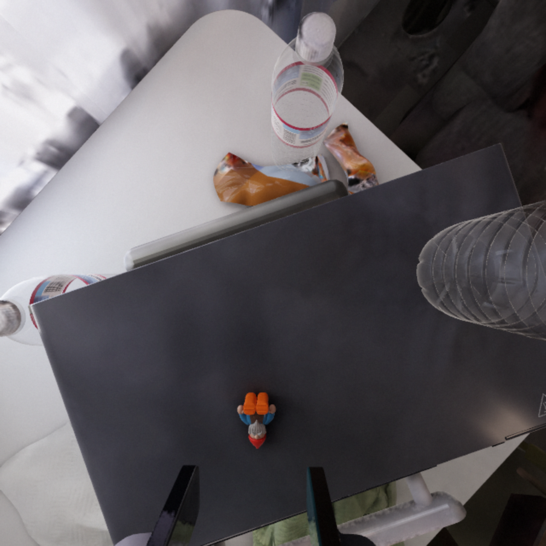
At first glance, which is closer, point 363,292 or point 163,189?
point 363,292

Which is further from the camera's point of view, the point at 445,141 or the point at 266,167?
the point at 445,141

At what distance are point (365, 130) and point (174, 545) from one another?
45.2cm

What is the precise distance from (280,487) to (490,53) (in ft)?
3.239

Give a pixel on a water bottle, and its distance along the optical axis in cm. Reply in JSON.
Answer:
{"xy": [310, 112], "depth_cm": 21.9}

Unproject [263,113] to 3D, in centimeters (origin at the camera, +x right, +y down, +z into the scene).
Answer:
(-1.5, -23.8, 37.0)

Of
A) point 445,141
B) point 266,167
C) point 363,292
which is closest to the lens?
point 363,292

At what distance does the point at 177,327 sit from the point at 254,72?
39.3 centimetres

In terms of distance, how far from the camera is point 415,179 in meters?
0.171

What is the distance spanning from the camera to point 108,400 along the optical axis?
172 mm

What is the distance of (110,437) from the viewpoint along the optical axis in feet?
0.564

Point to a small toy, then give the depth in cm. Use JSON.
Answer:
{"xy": [252, 417], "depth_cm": 16.4}

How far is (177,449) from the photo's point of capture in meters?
0.172

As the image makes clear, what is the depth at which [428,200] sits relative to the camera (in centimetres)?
17.1

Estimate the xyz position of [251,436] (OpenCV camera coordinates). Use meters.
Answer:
(-0.014, 0.108, 0.164)

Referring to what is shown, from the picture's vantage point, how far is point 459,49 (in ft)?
3.658

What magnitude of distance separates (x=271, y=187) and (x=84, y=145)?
291 millimetres

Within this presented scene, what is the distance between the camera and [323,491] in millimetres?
95

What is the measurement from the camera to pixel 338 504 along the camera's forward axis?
304mm

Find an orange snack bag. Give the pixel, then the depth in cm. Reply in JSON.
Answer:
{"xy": [339, 145], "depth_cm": 34.8}
